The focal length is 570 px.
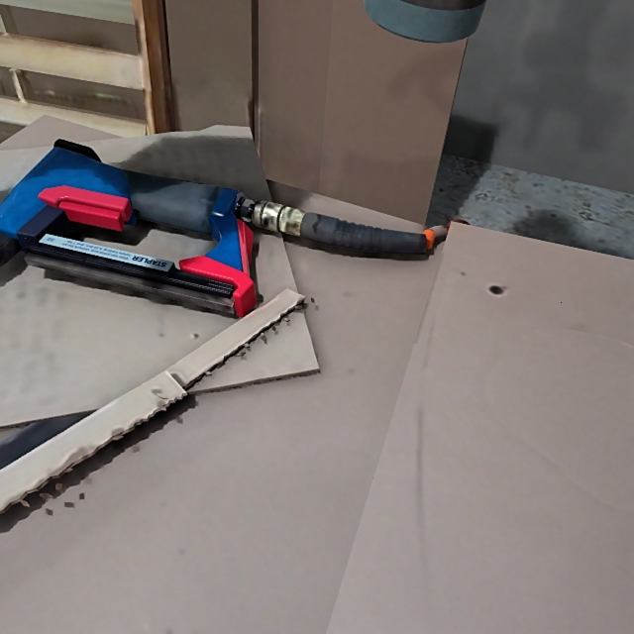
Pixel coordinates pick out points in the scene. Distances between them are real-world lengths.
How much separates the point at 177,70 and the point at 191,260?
51.16 inches

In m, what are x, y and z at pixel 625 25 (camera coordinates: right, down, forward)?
(0.790, -0.747, 1.471)

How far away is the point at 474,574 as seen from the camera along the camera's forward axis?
0.854 feet

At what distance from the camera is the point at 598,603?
0.826 feet

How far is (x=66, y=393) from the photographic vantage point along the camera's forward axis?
1.160 ft

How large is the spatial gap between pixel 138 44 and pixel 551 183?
4.173 ft

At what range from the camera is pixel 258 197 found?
48.0cm

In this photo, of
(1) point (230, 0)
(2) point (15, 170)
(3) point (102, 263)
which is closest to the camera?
(3) point (102, 263)

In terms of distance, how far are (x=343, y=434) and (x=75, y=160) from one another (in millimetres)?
305

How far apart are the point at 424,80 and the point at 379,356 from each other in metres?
1.007

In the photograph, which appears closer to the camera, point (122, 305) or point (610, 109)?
point (122, 305)

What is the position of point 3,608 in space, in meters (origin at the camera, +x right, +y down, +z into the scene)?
(-0.152, 0.142, 0.279)

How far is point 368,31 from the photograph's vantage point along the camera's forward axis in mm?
1208

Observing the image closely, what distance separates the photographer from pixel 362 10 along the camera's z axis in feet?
3.901

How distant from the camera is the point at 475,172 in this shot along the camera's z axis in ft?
6.105

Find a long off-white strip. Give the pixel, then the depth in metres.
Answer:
[12, 487], 0.299 metres

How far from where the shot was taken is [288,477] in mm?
322
